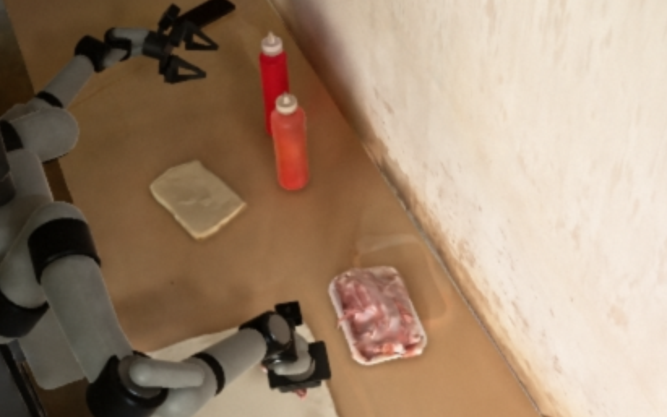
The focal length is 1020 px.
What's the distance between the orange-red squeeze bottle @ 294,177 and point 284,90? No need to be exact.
0.2 m
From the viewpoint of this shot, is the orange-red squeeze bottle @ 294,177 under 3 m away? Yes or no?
Yes
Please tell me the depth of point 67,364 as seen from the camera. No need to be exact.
1.7 m
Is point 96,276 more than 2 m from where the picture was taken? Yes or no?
No
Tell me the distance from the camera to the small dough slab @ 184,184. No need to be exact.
2.1 m
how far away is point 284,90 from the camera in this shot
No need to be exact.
2.2 m
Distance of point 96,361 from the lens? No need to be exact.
1.3 m
